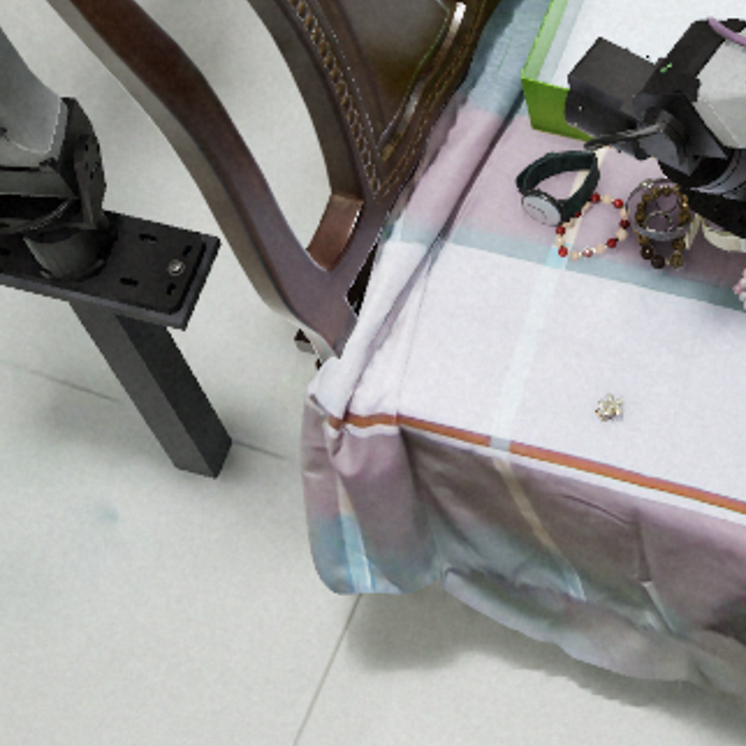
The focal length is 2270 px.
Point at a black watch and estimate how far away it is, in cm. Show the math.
Position in the image: (531, 198)
Edges: (537, 158), (584, 206)
Apparent size = √((584 − 537)² + (206 − 158)²) = 67 px
Real size ≈ 5.3 cm
Depth = focal length × real size ÷ apparent size = 2270 × 5.3 ÷ 67 = 179.6 cm
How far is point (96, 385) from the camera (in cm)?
219.9
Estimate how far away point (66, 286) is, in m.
1.770
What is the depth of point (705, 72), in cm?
140.9
